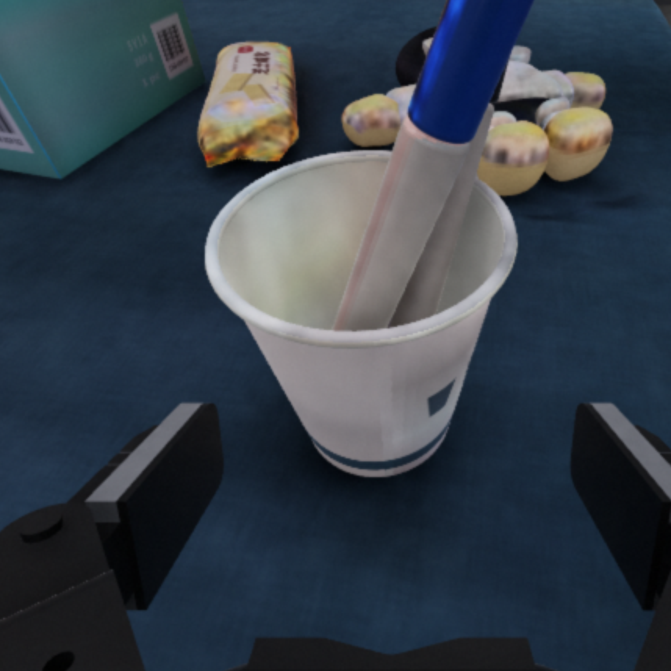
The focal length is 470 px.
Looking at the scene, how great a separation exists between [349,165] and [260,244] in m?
0.036

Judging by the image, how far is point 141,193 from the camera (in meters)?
0.299

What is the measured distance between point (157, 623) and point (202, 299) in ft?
0.427

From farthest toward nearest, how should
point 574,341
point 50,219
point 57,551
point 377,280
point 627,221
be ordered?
point 50,219 > point 627,221 > point 574,341 > point 377,280 > point 57,551

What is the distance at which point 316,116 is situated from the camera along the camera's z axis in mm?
349

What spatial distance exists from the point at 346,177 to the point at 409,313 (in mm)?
47

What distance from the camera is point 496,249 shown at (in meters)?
0.116

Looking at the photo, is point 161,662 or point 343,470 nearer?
point 161,662

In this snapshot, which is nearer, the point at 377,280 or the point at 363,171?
the point at 377,280

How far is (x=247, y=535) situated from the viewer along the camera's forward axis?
6.14 inches

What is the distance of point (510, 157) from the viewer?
233mm

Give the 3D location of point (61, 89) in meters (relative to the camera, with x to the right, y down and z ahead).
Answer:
(-0.161, -0.150, 0.302)

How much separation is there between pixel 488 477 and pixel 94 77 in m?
0.338

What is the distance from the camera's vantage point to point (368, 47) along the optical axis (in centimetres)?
44.0

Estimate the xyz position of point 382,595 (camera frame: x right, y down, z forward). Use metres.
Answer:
(0.015, 0.074, 0.139)

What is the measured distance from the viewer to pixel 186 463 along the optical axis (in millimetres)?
103

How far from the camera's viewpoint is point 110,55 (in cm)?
32.4
